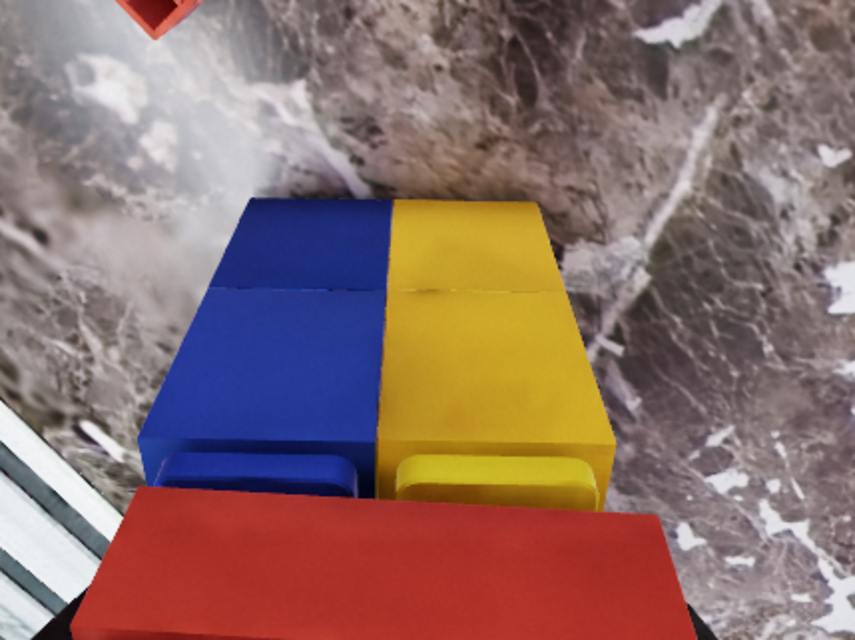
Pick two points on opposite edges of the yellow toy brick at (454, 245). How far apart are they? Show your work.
Physical span ≈ 3.2 cm
Edges: (390, 244), (551, 247)
Span in pixels = √((551 - 390)² + (247 - 244)²) = 161 px
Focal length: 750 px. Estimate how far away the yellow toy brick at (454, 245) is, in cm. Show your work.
Distance from the camera = focal length · physical span / span in pixels = 750 · 3.2 / 161 = 14.9 cm
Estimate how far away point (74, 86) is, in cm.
15.6
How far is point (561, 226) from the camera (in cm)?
17.1
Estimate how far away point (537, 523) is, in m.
0.089
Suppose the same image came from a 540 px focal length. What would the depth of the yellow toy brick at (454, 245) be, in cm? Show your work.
Distance from the camera = focal length · physical span / span in pixels = 540 · 3.2 / 161 = 10.7 cm
